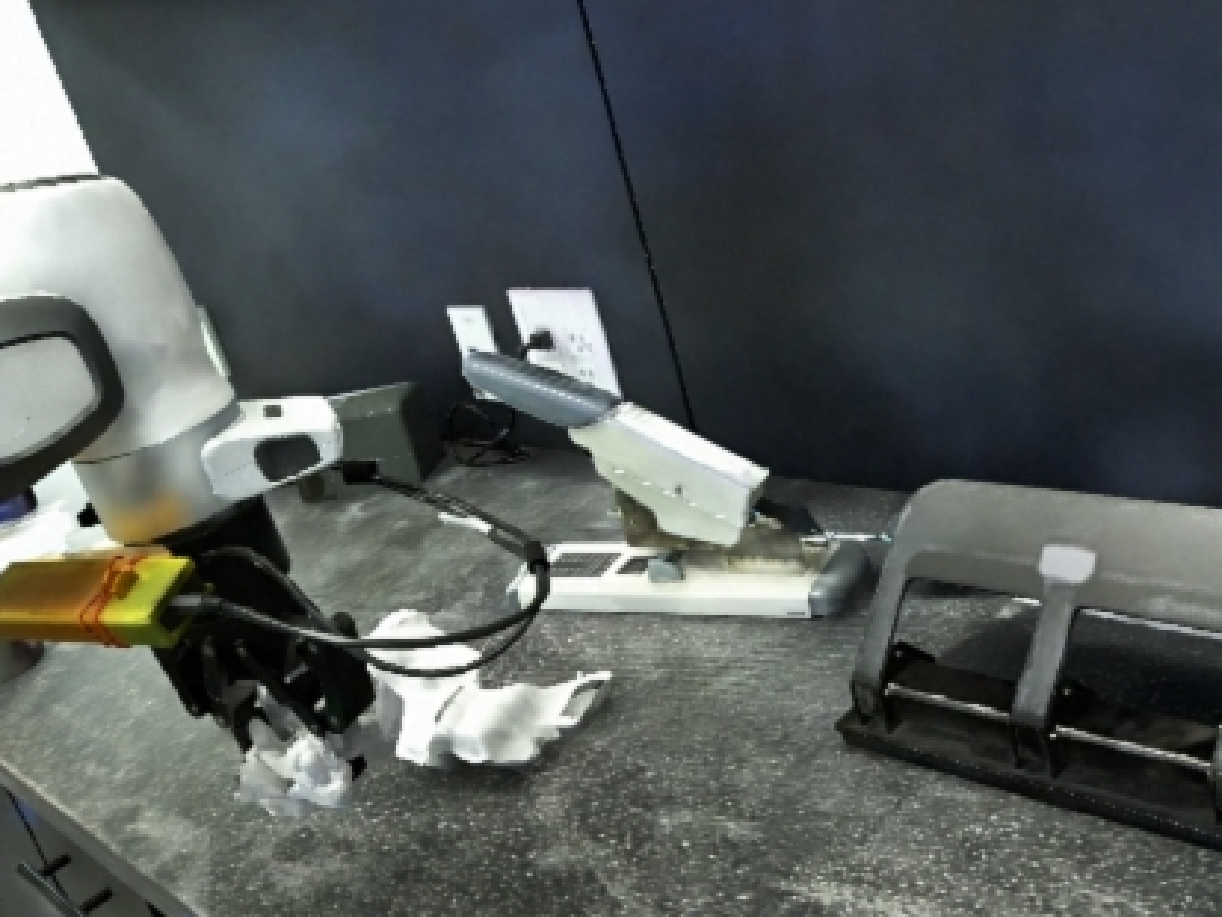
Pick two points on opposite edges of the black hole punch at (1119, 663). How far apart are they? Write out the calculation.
True size ≈ 16.9 cm
Edges: (1077, 811), (1165, 503)
Size in pixels = sqrt((1165 - 1077)^2 + (811 - 503)^2) = 320 px
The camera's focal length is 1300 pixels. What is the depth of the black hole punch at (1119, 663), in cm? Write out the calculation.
Distance = focal length * true size / size in pixels = 1300 * 16.9 / 320 = 68.7 cm
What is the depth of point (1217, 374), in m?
0.87
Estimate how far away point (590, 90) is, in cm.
116.8
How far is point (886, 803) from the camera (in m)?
0.74
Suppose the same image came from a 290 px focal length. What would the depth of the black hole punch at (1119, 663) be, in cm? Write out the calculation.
Distance = focal length * true size / size in pixels = 290 * 16.9 / 320 = 15.3 cm
